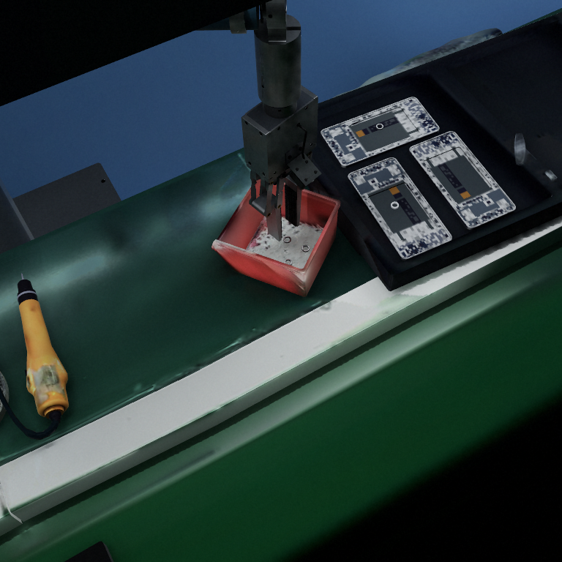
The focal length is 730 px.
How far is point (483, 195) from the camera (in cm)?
103.5
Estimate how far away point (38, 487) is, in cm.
86.3
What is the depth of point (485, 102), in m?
1.137
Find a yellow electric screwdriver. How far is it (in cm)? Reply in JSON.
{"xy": [42, 386], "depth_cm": 89.6}
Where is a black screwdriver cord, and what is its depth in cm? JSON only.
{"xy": [28, 434], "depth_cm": 86.8}
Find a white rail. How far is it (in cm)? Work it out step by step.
Pixel: (174, 424)
Edge pixels: (263, 336), (289, 384)
Size in the image = sqrt((289 - 263)^2 + (384 - 336)^2) = 55 px
True size ≈ 7.2 cm
Distance from the camera = focal length * true size / size in the image = 730 * 7.2 / 55 = 95.6 cm
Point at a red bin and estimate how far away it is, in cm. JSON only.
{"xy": [231, 252], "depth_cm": 97.3}
